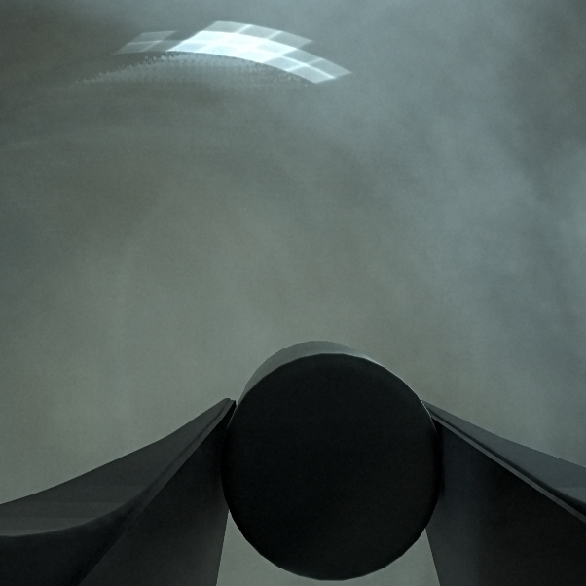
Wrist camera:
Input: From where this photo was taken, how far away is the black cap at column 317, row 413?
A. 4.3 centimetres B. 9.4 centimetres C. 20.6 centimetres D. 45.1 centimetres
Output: B
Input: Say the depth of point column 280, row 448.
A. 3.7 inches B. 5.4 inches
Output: A
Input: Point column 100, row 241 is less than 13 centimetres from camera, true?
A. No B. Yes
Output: A
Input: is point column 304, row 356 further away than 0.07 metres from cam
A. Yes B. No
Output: A
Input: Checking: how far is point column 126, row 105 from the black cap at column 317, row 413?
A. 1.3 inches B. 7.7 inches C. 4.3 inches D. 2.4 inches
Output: B
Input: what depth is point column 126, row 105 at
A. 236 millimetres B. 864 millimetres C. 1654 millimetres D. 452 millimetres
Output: A
